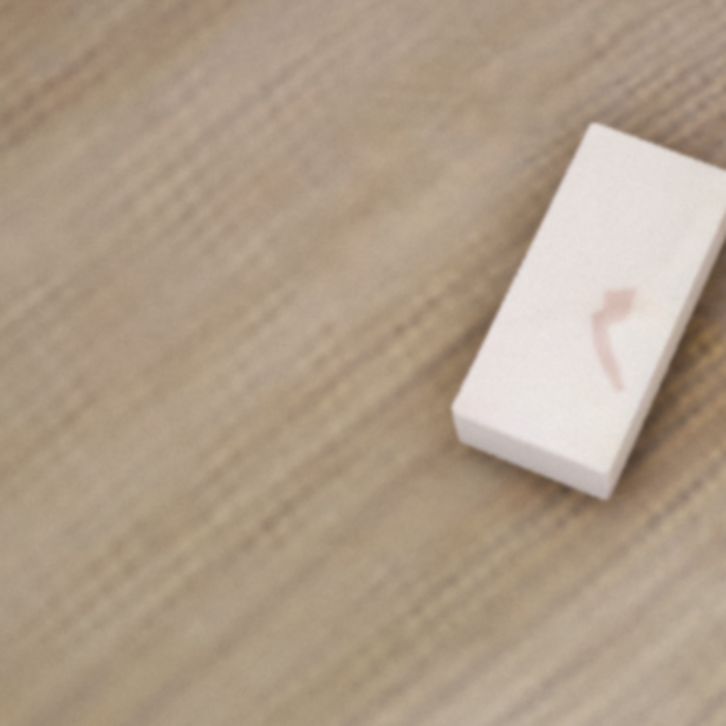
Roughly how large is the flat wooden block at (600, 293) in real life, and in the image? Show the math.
Real size ~ 6.2 cm
Endpoints: (524, 467), (665, 148)
Apparent size = sqrt((665 - 524)**2 + (467 - 148)**2) = 349 px
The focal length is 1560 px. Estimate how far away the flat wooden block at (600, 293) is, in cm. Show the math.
Depth = focal length * real size / apparent size = 1560 * 6.2 / 349 = 27.7 cm
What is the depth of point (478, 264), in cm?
28.8
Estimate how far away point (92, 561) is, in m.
0.269
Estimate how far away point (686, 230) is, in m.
0.271
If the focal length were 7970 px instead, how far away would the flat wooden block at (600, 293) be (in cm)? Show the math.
Depth = focal length * real size / apparent size = 7970 * 6.2 / 349 = 141.6 cm
